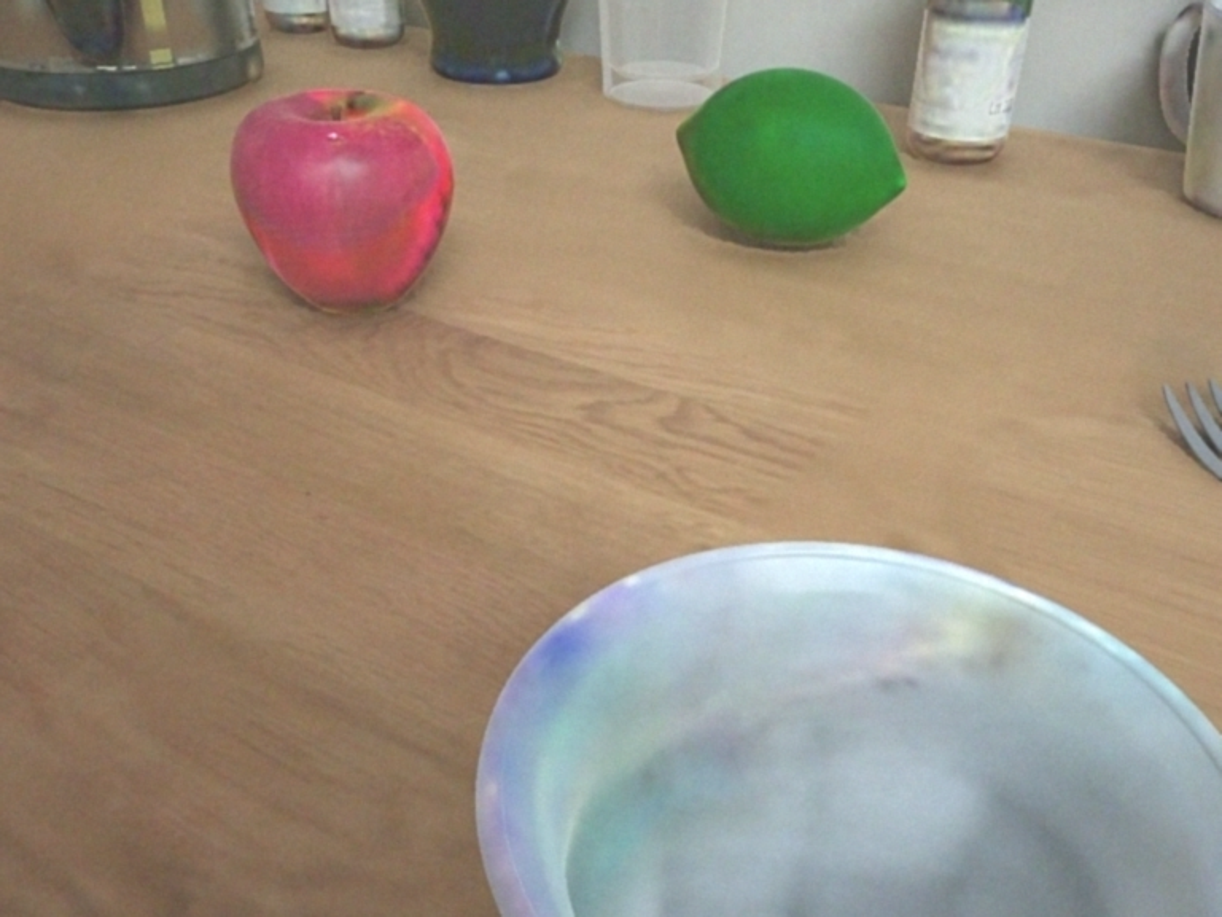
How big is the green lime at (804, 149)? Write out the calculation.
Physical size ≈ 7.3 cm
Opposite edges: (703, 200), (878, 113)
Size in pixels = √((878 − 703)² + (200 − 113)²) = 195 px
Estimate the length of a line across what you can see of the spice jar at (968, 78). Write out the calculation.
Physical size ≈ 4.7 cm
Opposite edges: (916, 71), (1016, 86)
Size in pixels = √((1016 − 916)² + (86 − 71)²) = 101 px
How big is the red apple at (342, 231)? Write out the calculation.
Physical size ≈ 7.7 cm
Opposite edges: (342, 89), (342, 313)
Size in pixels = 313 − 89 = 224 px
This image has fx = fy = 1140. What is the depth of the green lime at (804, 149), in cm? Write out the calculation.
Distance = focal length × physical size / size in pixels = 1140 × 7.3 / 195 = 42.7 cm
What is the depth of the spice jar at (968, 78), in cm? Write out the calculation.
Distance = focal length × physical size / size in pixels = 1140 × 4.7 / 101 = 53.0 cm
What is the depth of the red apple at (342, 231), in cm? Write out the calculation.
Distance = focal length × physical size / size in pixels = 1140 × 7.7 / 224 = 39.2 cm
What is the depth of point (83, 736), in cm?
23.3
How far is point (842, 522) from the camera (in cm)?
30.2
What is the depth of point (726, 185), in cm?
43.6
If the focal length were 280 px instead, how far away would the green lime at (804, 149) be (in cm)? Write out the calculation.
Distance = focal length × physical size / size in pixels = 280 × 7.3 / 195 = 10.5 cm
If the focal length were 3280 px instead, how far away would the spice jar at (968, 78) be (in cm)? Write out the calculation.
Distance = focal length × physical size / size in pixels = 3280 × 4.7 / 101 = 152.6 cm
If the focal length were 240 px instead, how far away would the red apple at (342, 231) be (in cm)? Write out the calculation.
Distance = focal length × physical size / size in pixels = 240 × 7.7 / 224 = 8.2 cm
